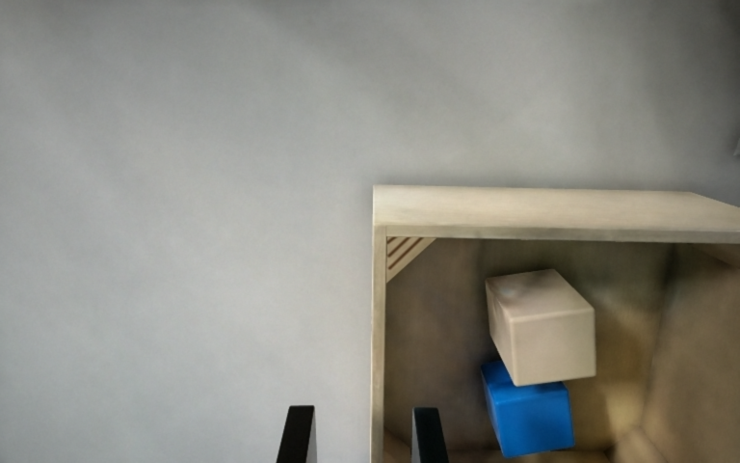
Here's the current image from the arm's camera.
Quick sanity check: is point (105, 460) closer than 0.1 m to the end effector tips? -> Nope.
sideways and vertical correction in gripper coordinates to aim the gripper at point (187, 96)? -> Left: 0.071 m; up: 0.091 m.
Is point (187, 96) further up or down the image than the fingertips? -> Up.
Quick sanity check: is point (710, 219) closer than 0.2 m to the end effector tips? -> Yep.
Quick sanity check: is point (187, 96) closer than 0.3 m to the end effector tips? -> Yep.
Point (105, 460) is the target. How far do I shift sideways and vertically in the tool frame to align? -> Left: 0.130 m; down: 0.083 m.
